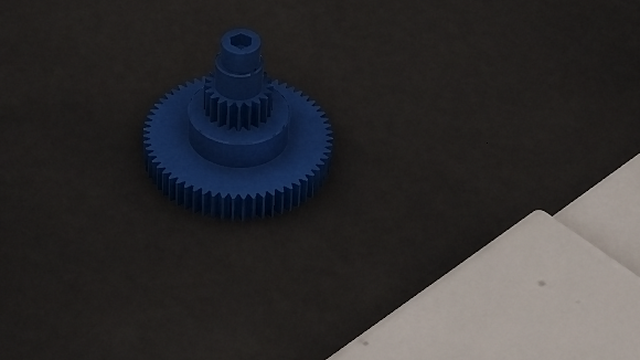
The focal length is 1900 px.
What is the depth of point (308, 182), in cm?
61.8
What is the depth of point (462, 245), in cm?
61.2
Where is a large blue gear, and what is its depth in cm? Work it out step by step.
Location: (243, 179)
Edge pixels: (143, 145), (332, 153)
Span in pixels = √((332 - 143)² + (153 - 145)²) = 189 px
Real span ≈ 6.2 cm
Depth = focal length · real span / span in pixels = 1900 · 6.2 / 189 = 62.3 cm
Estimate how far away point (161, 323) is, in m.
0.577
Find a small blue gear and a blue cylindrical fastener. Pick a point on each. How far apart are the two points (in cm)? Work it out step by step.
Small blue gear: pixel (249, 107), depth ≈ 60.6 cm
Blue cylindrical fastener: pixel (232, 55), depth ≈ 59.7 cm
Gap across the image ≈ 1.7 cm
Depth gap = 60.6 - 59.7 = 0.9 cm
Straight-line distance = √(gap across the image² + depth gap²) = √(1.7² + 0.9²) = 1.9 cm
